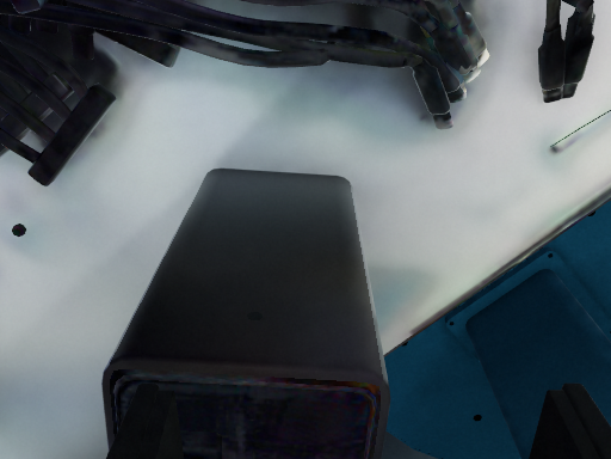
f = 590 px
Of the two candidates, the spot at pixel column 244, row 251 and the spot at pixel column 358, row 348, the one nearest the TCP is the spot at pixel column 358, row 348.
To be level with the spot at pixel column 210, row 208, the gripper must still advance 11.2 cm.
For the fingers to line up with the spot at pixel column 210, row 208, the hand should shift 4.7 cm left.
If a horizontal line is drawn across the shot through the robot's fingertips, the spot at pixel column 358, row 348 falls above it.
